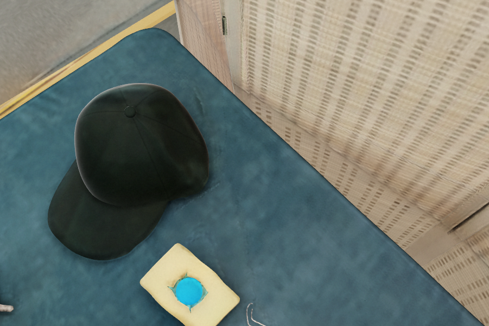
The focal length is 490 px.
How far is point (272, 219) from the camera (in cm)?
70.3
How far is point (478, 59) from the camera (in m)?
0.56
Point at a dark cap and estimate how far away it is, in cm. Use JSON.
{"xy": [150, 142], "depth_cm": 64.8}
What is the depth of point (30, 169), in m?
0.75
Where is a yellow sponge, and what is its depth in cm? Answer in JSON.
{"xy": [186, 288], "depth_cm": 61.9}
